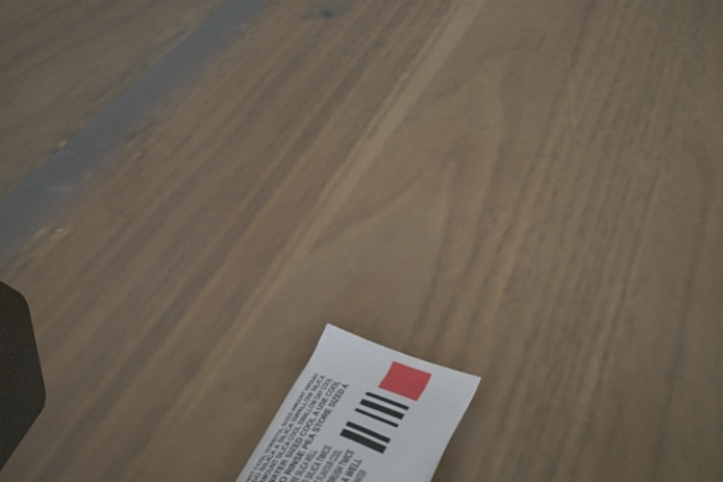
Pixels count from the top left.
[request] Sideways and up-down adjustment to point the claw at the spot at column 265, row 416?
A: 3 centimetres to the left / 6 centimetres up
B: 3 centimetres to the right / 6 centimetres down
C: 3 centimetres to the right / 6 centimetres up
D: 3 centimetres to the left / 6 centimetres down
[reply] D: 3 centimetres to the left / 6 centimetres down
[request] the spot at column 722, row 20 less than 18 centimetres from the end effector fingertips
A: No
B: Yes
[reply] A: No
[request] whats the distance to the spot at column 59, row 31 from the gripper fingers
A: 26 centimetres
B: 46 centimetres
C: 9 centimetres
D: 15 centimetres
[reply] A: 26 centimetres
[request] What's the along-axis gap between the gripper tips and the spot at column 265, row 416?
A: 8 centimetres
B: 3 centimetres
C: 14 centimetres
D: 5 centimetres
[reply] A: 8 centimetres
